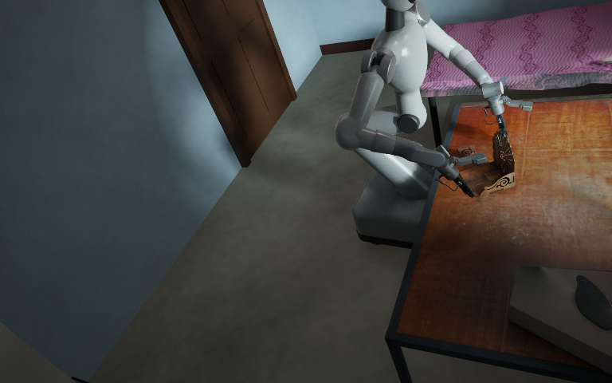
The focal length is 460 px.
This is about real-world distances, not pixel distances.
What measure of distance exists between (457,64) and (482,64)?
23.78 inches

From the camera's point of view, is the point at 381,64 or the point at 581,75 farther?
the point at 581,75

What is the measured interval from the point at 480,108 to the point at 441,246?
3.292 feet

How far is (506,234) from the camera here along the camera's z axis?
71.88 inches

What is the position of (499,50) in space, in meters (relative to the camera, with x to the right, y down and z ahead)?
(1.157, -0.842, 2.744)

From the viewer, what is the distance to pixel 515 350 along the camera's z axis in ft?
4.84

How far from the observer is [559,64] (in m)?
2.46

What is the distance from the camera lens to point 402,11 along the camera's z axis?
72.53 inches

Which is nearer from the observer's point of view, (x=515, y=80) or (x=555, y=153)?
(x=555, y=153)

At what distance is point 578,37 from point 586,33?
0.06m

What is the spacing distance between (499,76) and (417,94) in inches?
29.63

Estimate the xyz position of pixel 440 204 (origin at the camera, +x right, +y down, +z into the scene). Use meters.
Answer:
(0.603, 0.059, 2.059)

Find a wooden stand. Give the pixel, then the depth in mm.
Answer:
[496, 187], 2019 mm

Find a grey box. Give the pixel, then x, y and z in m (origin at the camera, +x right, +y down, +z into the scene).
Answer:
(539, 291), at (0.767, 0.328, 1.503)

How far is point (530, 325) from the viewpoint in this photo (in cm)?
148.2

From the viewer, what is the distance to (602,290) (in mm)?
1442

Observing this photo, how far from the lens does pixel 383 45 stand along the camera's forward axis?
182.9 centimetres

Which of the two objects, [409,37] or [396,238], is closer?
[409,37]

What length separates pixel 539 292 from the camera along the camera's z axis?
4.926 ft
